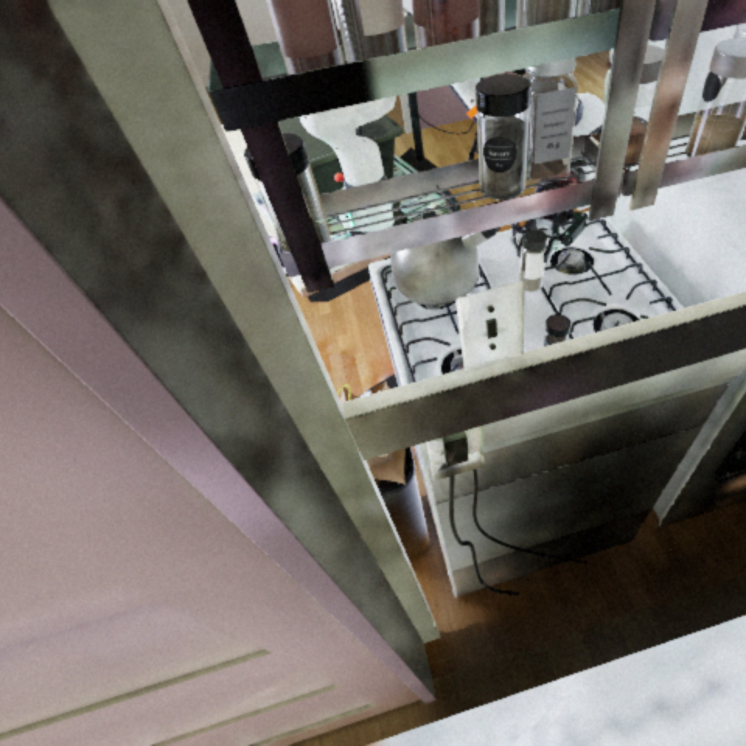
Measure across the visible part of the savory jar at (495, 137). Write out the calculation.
Actual size ~ 4.4 cm
Edge pixels: (477, 137), (528, 137)
Size in the image = 528 - 477 = 51 px
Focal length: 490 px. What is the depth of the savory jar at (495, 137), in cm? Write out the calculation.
Depth = focal length * actual size / size in the image = 490 * 4.4 / 51 = 42.3 cm
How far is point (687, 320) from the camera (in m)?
0.61
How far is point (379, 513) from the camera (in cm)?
77.6
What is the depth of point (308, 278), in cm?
42.4
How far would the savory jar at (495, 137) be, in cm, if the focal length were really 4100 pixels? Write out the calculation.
Depth = focal length * actual size / size in the image = 4100 * 4.4 / 51 = 353.7 cm
